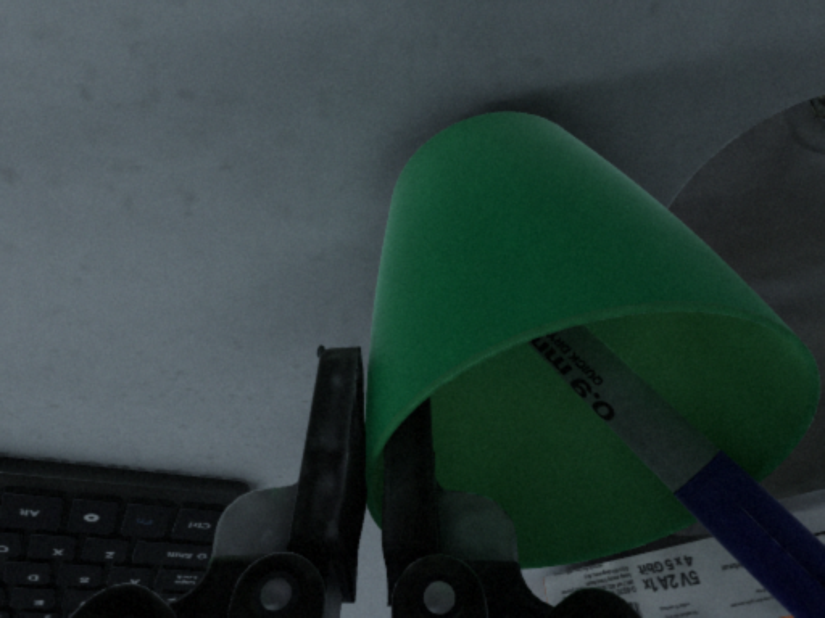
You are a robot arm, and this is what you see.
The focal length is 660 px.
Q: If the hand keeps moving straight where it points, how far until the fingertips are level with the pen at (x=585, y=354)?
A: 0.8 cm
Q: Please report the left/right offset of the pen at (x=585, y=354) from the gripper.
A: 4.1 cm to the right
